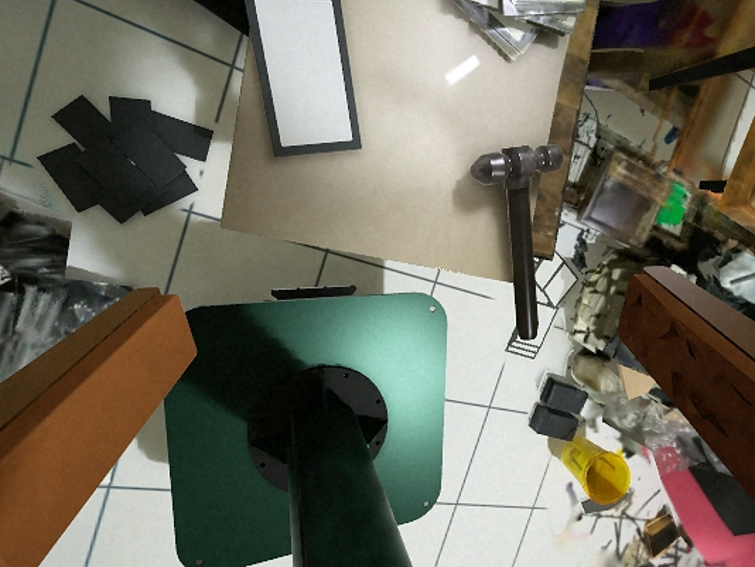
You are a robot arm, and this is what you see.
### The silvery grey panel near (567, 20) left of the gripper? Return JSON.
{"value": false}

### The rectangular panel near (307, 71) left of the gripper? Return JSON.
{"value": true}

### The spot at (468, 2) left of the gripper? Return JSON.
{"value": false}

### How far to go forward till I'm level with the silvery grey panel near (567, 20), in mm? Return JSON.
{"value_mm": 329}

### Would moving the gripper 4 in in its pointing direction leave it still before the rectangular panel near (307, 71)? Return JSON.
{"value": true}

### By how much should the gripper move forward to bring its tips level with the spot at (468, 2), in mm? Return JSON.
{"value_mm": 320}

